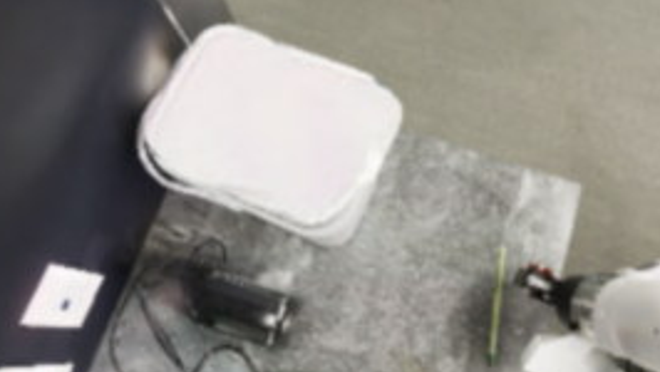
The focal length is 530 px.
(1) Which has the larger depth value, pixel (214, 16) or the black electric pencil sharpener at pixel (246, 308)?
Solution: pixel (214, 16)
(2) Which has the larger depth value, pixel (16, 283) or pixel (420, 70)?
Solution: pixel (420, 70)
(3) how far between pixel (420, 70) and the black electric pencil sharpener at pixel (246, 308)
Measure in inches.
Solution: 52.7 inches
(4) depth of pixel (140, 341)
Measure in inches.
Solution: 31.5 inches
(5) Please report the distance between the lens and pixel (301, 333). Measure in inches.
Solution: 30.7 inches
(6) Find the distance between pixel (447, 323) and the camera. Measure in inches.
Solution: 30.0 inches
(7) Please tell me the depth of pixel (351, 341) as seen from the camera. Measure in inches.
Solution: 30.3 inches
